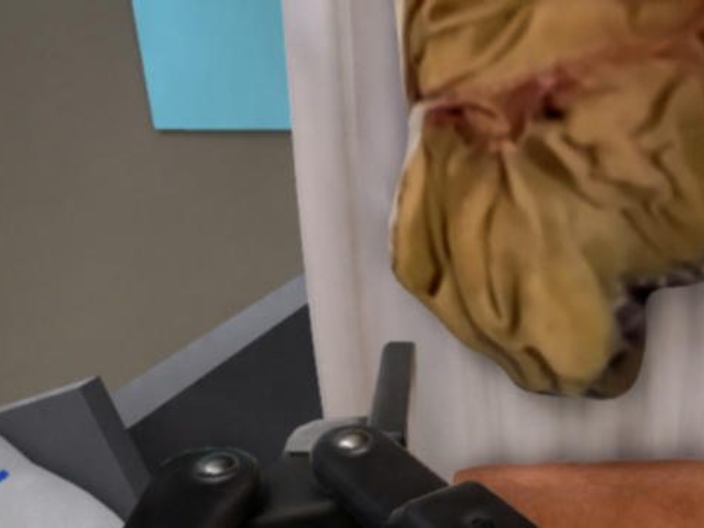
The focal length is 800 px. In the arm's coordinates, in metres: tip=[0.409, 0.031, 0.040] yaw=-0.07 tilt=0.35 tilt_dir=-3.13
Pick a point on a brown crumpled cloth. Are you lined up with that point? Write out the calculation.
Brown crumpled cloth: pixel (647, 153)
Spot straight below the gripper: (656, 243)
Gap right in the picture ≈ -0.005 m
Gap up in the picture ≈ 0.028 m
Picture right, in the arm's axes = (cos(yaw), sin(yaw)) = (cos(-0.07), sin(-0.07)) = (0.998, -0.070)
Picture up, in the arm's axes = (-sin(yaw), cos(yaw)) = (0.070, 0.998)
Move = gap right × picture right + gap up × picture up = -0.005 × (0.998, -0.070) + 0.028 × (0.070, 0.998) = (-0.003, 0.028) m
Goal = tip + move = (0.409, 0.031) + (-0.003, 0.028) = (0.406, 0.059) m
Distance to move = √((-0.003)² + 0.028²) = 0.028 m
Lined up (within 0.02 m)? 0.028 ≥ 0.02, so no
